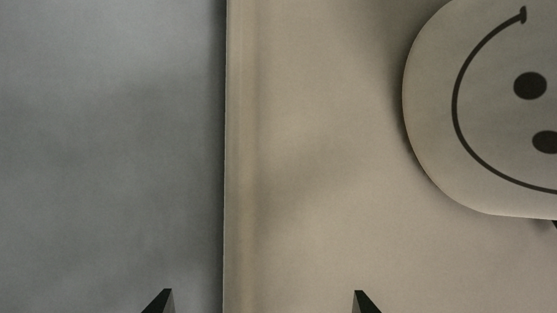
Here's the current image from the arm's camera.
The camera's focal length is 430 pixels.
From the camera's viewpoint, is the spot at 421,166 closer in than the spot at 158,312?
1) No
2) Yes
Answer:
1
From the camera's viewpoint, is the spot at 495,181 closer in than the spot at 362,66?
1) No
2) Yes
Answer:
2
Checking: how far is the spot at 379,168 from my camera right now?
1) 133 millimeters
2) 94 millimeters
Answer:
1
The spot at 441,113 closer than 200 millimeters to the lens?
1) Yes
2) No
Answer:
1
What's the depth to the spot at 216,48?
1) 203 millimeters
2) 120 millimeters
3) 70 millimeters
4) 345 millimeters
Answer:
2
